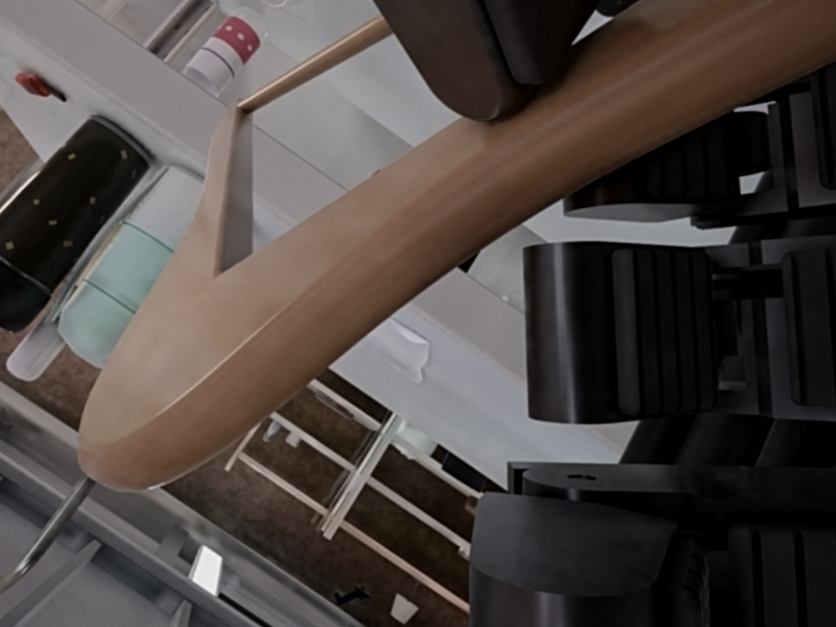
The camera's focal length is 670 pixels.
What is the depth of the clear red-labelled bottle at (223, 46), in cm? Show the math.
True size ≈ 7.0 cm
Endpoints: (211, 36), (244, 64)
Size in the image = √((244 - 211)² + (64 - 36)²) = 43 px
Depth = focal length × true size / size in the image = 670 × 7.0 / 43 = 109.1 cm
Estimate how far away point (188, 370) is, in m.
0.108
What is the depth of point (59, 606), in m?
0.753
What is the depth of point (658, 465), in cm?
8.0
